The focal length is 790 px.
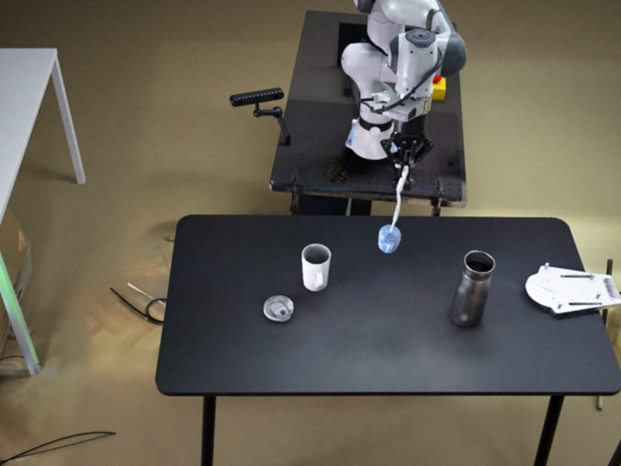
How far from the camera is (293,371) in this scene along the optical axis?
7.099 feet

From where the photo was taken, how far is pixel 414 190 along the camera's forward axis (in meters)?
2.650

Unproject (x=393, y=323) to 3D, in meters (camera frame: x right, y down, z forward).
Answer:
(0.242, 0.263, 2.294)

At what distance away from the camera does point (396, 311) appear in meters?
2.327

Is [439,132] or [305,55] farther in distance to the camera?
[305,55]

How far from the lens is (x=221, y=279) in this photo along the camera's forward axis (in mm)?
2396

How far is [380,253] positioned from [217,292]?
531mm

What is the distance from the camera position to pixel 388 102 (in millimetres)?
1797

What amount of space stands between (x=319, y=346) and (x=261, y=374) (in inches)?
7.44

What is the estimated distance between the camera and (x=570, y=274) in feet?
7.944

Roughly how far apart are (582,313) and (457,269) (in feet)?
1.279

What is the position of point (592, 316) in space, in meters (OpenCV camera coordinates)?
(0.837, 0.247, 2.333)

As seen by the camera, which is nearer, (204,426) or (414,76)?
(414,76)

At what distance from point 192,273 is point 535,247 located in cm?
109.5

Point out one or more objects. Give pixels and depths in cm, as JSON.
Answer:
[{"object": "bottle brush", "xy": [389, 231], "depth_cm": 211.1}, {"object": "white mug", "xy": [314, 254], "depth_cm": 236.1}, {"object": "silver cup", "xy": [470, 281], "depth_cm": 216.5}, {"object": "cup lid", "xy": [281, 306], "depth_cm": 231.3}]

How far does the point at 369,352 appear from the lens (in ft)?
7.271

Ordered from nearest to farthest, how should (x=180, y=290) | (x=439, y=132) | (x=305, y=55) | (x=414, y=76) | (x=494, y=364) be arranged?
1. (x=414, y=76)
2. (x=494, y=364)
3. (x=180, y=290)
4. (x=439, y=132)
5. (x=305, y=55)

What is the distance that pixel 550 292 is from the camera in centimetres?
236.6
